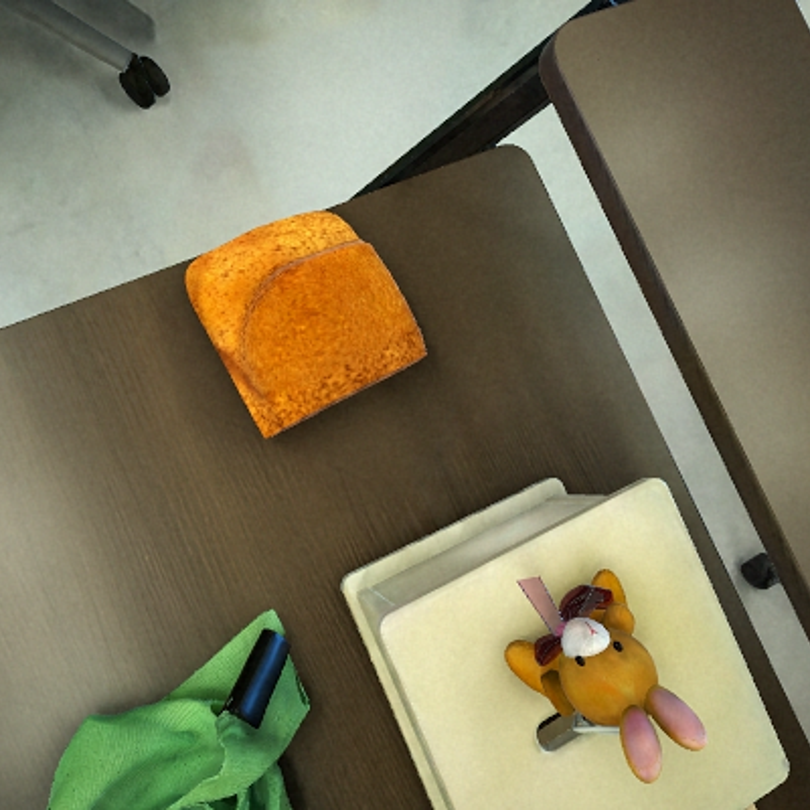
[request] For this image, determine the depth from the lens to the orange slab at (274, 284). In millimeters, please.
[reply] 357 mm
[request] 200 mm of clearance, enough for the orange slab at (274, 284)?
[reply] Yes
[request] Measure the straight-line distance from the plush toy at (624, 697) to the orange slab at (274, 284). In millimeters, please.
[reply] 244 mm
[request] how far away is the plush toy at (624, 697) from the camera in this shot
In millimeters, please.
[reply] 249 mm
